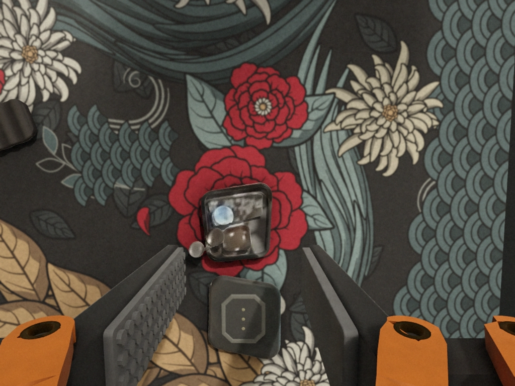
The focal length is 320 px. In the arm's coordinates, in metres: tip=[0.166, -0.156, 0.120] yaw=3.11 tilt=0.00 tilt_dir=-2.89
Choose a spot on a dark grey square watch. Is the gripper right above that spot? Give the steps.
Dark grey square watch: at (253, 320)
Spot straight below the gripper: (246, 249)
Error right in the image: about 0.004 m
Error up in the image: about -0.038 m
Image right, in the arm's axes = (cos(yaw), sin(yaw)) = (cos(3.11), sin(3.11)) = (-1.000, 0.032)
Image up, in the arm's axes = (-sin(yaw), cos(yaw)) = (-0.032, -1.000)
Move = error right * image right + error up * image up = 0.004 * (-1.000, 0.032) + (-0.038) * (-0.032, -1.000) = (-0.003, 0.038) m
Goal = tip + move = (0.166, -0.156) + (-0.003, 0.038) = (0.163, -0.118) m
Distance to move = sqrt((-0.003)^2 + 0.038^2) = 0.038 m
Lined up (within 0.02 m)? 0.038 >= 0.02, so no
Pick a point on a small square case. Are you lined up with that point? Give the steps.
Small square case: at (223, 211)
Spot straight below the gripper: (246, 249)
Error right in the image: about -0.011 m
Error up in the image: about 0.020 m
Image right, in the arm's axes = (cos(yaw), sin(yaw)) = (cos(3.11), sin(3.11)) = (-1.000, 0.032)
Image up, in the arm's axes = (-sin(yaw), cos(yaw)) = (-0.032, -1.000)
Move = error right * image right + error up * image up = -0.011 * (-1.000, 0.032) + 0.020 * (-0.032, -1.000) = (0.010, -0.020) m
Goal = tip + move = (0.166, -0.156) + (0.010, -0.020) = (0.176, -0.176) m
Distance to move = sqrt(0.010^2 + (-0.020)^2) = 0.022 m
Lined up (within 0.02 m)? 0.022 >= 0.02, so no
